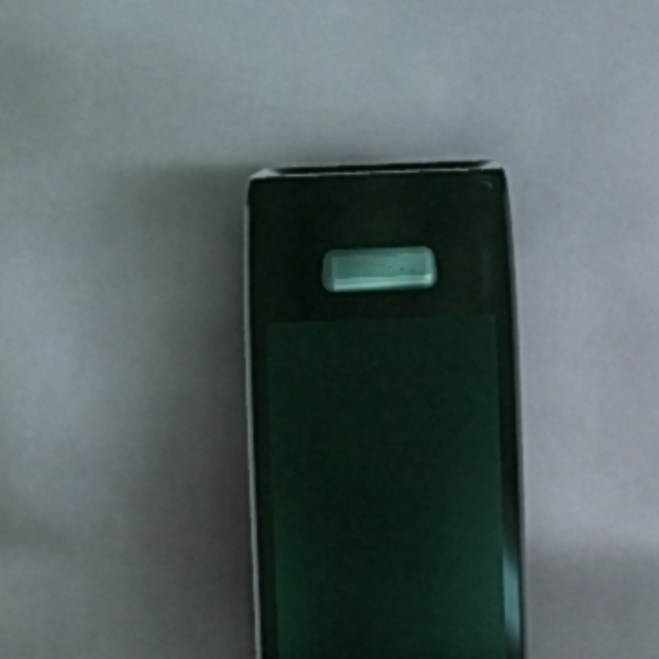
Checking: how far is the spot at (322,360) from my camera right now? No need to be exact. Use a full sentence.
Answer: Along the camera's viewing axis, the spot at (322,360) is 0.12 m out.
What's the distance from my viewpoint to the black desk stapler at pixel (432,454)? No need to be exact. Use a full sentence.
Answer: From the viewpoint of this photo, the black desk stapler at pixel (432,454) is 0.12 m away.
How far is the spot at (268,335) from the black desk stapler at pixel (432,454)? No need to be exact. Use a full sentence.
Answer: Going straight from the spot at (268,335) to the black desk stapler at pixel (432,454) covers 0.02 m.
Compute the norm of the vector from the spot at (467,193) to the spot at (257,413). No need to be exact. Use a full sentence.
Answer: The distance of the spot at (467,193) from the spot at (257,413) is about 0.03 m.
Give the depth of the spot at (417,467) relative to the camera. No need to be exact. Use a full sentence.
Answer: Seen from the camera, the spot at (417,467) lies at a depth of 0.12 m.
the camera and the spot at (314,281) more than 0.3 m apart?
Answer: nope
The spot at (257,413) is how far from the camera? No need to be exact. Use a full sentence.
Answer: The spot at (257,413) lies at roughly 0.13 m from the camera.
